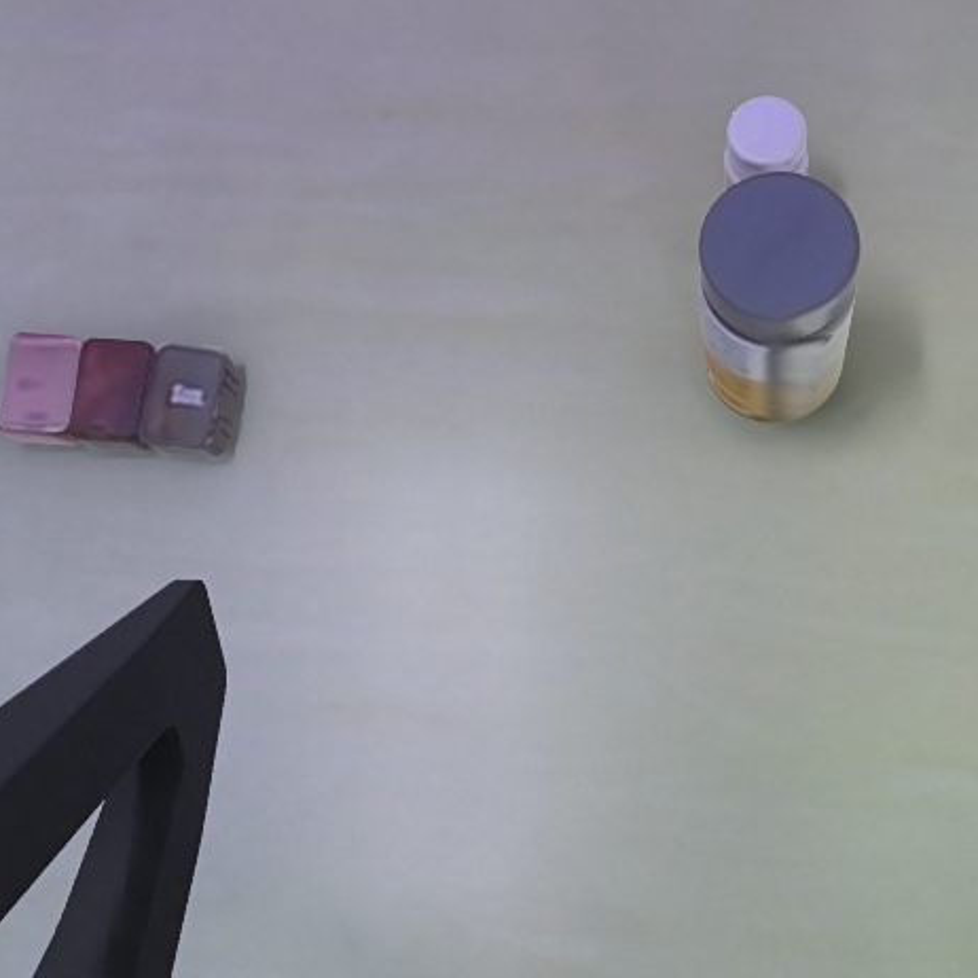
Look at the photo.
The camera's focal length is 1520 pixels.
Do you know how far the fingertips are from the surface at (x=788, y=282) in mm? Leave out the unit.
345
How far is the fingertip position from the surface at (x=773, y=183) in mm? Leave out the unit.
362
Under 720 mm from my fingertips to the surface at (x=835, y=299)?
yes
